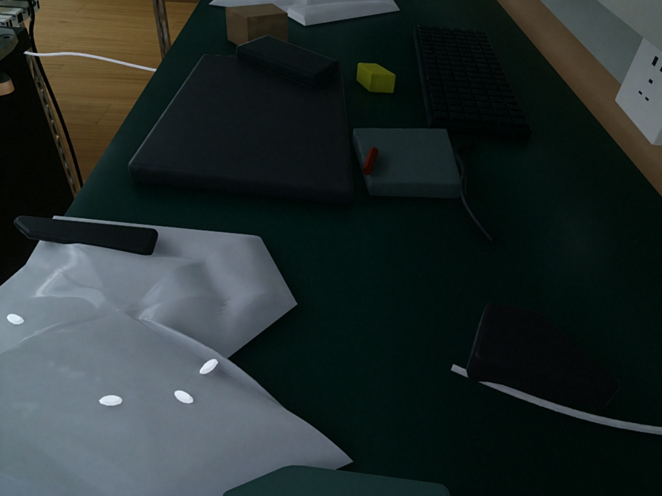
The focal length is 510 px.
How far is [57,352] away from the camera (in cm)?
30.6

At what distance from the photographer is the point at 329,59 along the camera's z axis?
2.194ft

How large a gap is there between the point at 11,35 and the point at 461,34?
662 millimetres

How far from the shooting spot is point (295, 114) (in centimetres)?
58.8

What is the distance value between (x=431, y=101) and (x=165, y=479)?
54.0 cm

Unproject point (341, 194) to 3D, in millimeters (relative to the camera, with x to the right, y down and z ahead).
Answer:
(10, -51, 489)

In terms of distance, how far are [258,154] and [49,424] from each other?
31.5cm

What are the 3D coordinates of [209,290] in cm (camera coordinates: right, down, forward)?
(-8.7, 3.1, 36.5)

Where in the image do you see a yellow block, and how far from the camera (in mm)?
[385, 81], 686 mm

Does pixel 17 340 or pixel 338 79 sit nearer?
pixel 17 340

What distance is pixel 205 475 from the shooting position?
0.276 metres

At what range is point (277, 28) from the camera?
781 mm

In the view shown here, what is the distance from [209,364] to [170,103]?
1.265 feet

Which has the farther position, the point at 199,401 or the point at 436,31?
the point at 436,31

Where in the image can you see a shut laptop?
(273, 139)

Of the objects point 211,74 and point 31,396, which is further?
point 211,74

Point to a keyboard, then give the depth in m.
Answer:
(451, 91), 0.670 m

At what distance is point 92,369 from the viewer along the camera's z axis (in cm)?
30.0

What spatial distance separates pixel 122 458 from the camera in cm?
27.7

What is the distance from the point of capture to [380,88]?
0.693 meters
